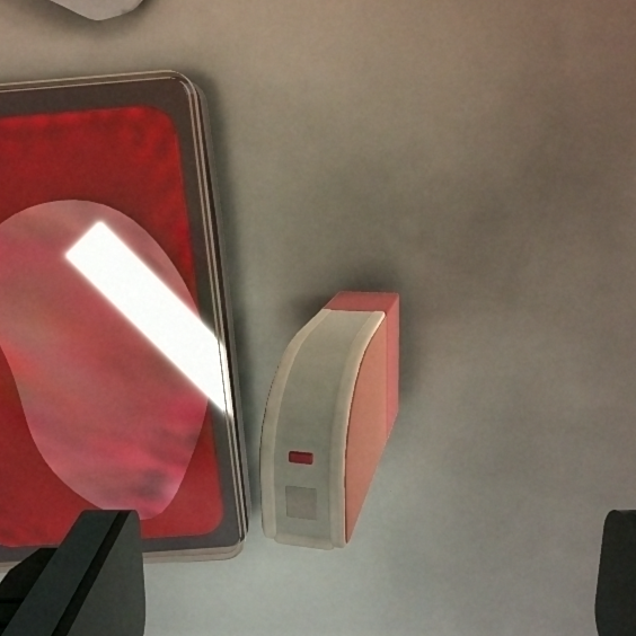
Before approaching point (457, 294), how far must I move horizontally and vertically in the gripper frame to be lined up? right: 3.0 cm and up: 2.1 cm
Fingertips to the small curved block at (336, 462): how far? about 2.3 cm
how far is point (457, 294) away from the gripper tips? about 9.6 cm
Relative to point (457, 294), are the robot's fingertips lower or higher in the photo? lower
